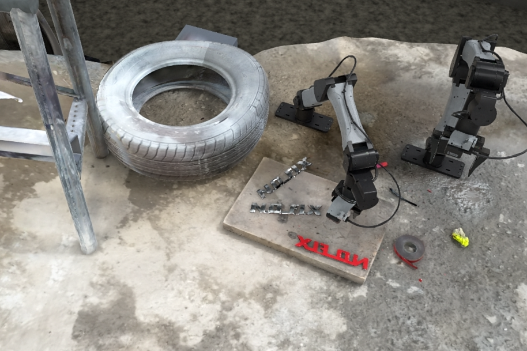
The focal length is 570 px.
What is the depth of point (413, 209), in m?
1.808
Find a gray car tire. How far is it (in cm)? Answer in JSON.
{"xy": [123, 91], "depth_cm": 190.3}
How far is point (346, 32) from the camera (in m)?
2.811
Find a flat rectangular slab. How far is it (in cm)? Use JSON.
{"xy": [319, 189], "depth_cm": 180.8}
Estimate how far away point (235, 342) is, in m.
1.570
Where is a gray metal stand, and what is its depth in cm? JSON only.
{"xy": [62, 153], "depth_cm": 141.9}
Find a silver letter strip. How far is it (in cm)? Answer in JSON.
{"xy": [270, 211], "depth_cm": 175.9}
